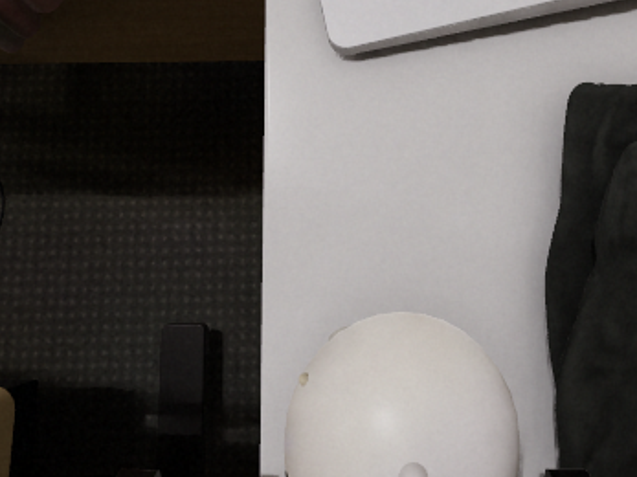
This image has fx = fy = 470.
Prompt: Which is at a greater distance from the camera, the spot at (199, 122) or the spot at (412, 474)?
Response: The spot at (199, 122).

Prompt: Between the spot at (199, 122) and the spot at (412, 474), what's the distance?
Response: 1.123 metres.

Prompt: Give me the depth of the spot at (213, 437).
Response: 1.055 metres.

